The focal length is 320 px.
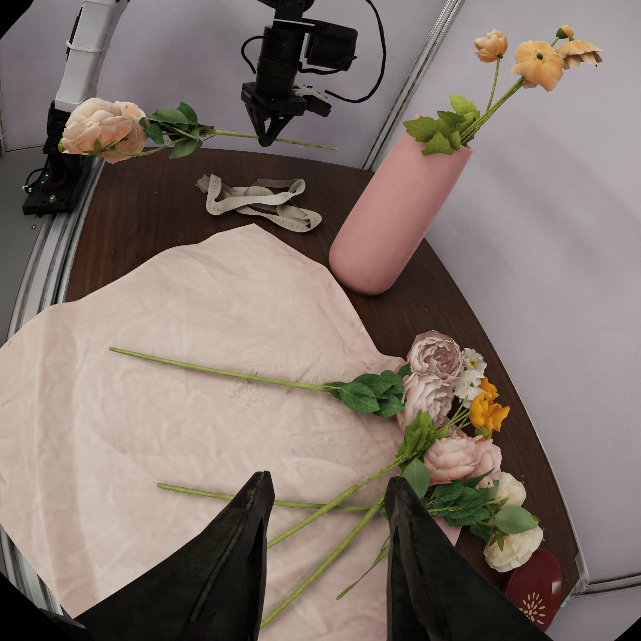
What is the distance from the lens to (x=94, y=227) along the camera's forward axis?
40.1cm

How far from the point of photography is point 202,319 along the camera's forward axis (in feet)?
1.215

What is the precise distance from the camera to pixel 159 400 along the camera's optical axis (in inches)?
11.95

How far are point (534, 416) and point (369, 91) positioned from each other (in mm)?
857

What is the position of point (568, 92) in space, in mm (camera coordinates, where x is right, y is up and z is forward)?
(444, 408, 341)

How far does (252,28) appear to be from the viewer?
1.540 feet

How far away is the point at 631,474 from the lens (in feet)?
0.974

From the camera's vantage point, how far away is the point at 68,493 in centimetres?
20.3

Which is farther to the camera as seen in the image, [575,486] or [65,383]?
[575,486]

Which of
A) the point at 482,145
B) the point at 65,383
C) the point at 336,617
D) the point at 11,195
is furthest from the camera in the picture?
the point at 482,145

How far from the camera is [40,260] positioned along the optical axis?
33.2 cm

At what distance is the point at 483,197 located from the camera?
1.868ft

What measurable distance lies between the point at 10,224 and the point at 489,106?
715mm

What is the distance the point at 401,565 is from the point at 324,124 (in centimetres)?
89.9

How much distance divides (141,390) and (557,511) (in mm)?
676

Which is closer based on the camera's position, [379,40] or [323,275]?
[323,275]

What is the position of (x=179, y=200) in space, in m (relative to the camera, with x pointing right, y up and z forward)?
(-0.251, 0.214, 0.499)
